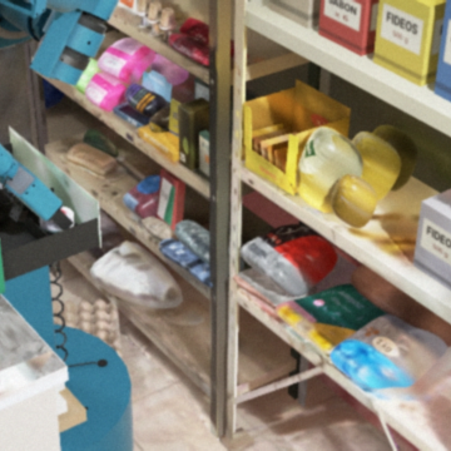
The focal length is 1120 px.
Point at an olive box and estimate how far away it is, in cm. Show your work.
Position in the image: (189, 124)
Edge pixels: (193, 100), (193, 169)
Size in the image = 169 - 100 = 69 px
Actual size ≈ 17.5 cm
Depth = focal length * actual size / size in the image = 1120 * 17.5 / 69 = 284.1 cm
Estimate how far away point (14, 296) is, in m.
2.69
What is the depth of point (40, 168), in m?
2.18
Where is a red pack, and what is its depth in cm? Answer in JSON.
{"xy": [177, 41], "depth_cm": 264.4}
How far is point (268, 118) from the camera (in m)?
2.65
